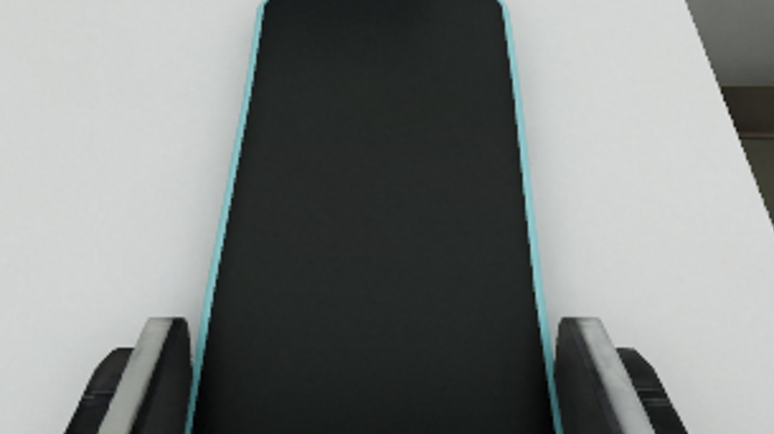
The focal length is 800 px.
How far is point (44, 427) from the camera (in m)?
0.155
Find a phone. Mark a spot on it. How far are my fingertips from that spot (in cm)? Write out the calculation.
Where the fingertips would meet: at (373, 336), depth ≈ 15.8 cm
Phone: at (318, 371), depth ≈ 15.2 cm
Ahead = object depth − fingertip depth = 15.2 − 15.8 = -0.6 cm
Right of the fingertips ≈ -1.0 cm
Down from the fingertips ≈ 0.5 cm
Total distance = √(ahead² + right² + down²) = √((-0.6)² + (-1.0)² + 0.5²) = 1.3 cm
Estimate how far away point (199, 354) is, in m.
0.154
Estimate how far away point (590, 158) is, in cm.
20.0
